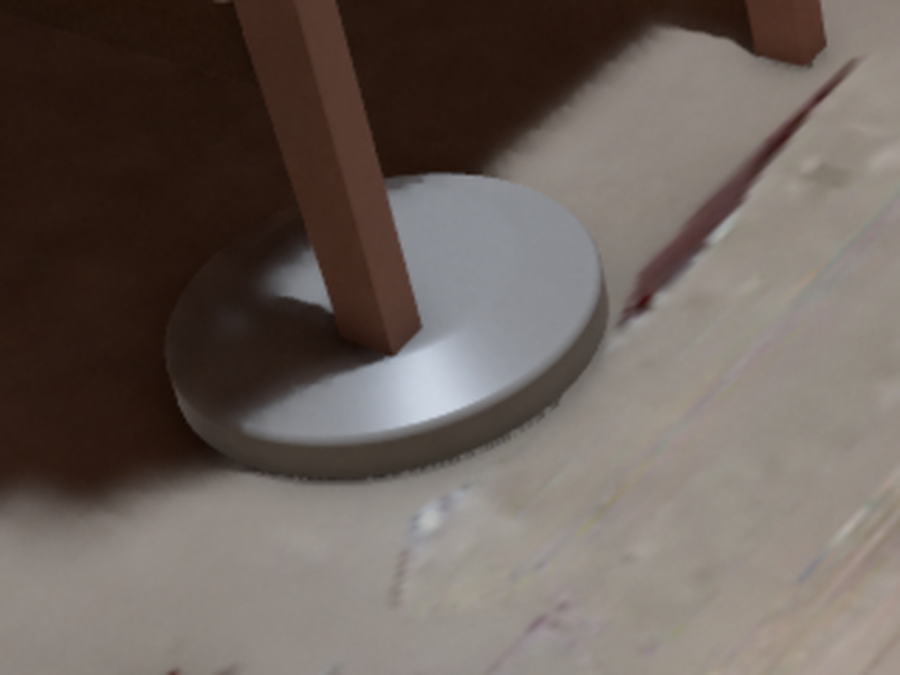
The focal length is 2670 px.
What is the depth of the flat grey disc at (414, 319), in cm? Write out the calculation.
Physical span ≈ 21.5 cm
Endpoints: (175, 389), (601, 265)
Span in pixels = √((601 - 175)² + (389 - 265)²) = 444 px
Distance = focal length · physical span / span in pixels = 2670 · 21.5 / 444 = 129.3 cm
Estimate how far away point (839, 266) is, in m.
1.299
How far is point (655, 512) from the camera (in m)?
1.183
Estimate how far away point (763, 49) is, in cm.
145.7
